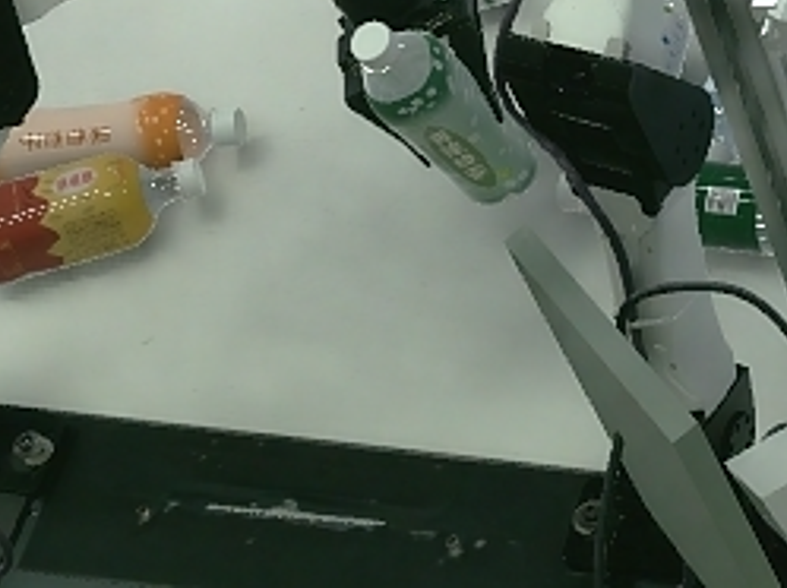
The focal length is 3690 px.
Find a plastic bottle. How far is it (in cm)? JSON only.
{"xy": [42, 207], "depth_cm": 283.2}
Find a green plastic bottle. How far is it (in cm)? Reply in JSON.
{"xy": [425, 80], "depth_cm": 251.9}
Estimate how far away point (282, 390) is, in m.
2.72
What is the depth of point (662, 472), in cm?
179.8
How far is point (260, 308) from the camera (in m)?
2.78
